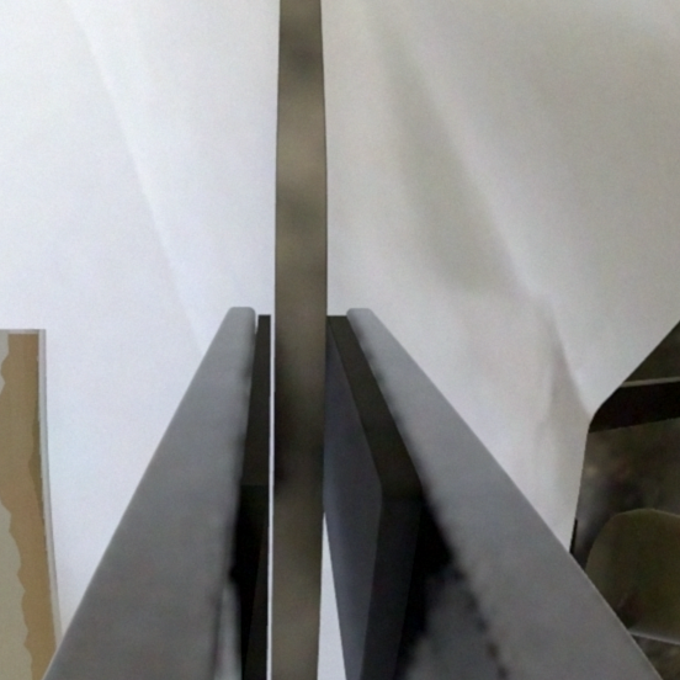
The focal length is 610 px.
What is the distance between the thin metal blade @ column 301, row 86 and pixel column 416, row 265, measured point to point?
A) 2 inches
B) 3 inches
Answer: A
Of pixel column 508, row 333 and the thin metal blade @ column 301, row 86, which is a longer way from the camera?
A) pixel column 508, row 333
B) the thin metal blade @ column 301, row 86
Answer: A
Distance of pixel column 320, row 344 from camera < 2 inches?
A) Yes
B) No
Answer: B
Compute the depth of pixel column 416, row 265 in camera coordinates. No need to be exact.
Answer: 5 inches
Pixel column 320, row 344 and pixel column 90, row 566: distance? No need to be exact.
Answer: 3 inches
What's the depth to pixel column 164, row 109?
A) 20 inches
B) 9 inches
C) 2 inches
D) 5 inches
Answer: D
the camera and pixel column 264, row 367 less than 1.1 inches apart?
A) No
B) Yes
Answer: A
